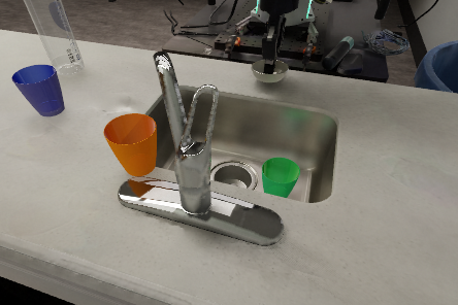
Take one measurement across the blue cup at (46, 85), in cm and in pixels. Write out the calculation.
Physical span ≈ 7.1 cm
Edge pixels: (27, 100), (57, 78)
Span in the image = √((57 − 27)² + (100 − 78)²) = 37 px
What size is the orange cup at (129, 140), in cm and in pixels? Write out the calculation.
Physical span ≈ 9.5 cm
Edge pixels: (129, 113), (129, 173)
Span in the image = 173 − 113 = 60 px
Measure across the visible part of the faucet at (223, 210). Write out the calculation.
Physical span ≈ 25.0 cm
Edge pixels: (124, 182), (283, 227)
Span in the image = √((283 − 124)² + (227 − 182)²) = 165 px
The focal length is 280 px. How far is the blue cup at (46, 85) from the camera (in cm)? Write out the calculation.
Depth = focal length × physical span / span in the image = 280 × 7.1 / 37 = 53.7 cm
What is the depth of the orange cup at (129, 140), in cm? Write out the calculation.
Depth = focal length × physical span / span in the image = 280 × 9.5 / 60 = 44.3 cm
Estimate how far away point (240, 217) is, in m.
0.39
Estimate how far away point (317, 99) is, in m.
0.61
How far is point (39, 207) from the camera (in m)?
0.43
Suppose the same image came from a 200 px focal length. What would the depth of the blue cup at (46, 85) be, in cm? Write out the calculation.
Depth = focal length × physical span / span in the image = 200 × 7.1 / 37 = 38.4 cm
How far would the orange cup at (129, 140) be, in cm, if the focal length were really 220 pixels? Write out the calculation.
Depth = focal length × physical span / span in the image = 220 × 9.5 / 60 = 34.8 cm
